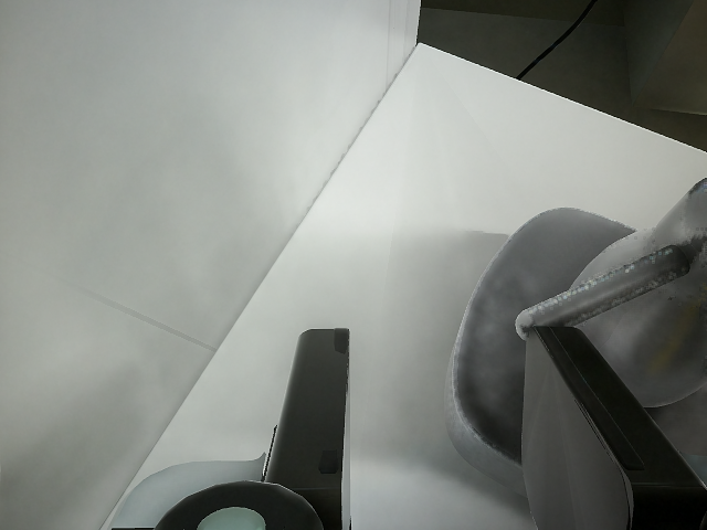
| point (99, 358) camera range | 11 centimetres |
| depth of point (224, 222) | 13 centimetres |
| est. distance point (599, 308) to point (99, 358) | 7 centimetres |
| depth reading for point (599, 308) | 9 centimetres |
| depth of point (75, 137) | 8 centimetres |
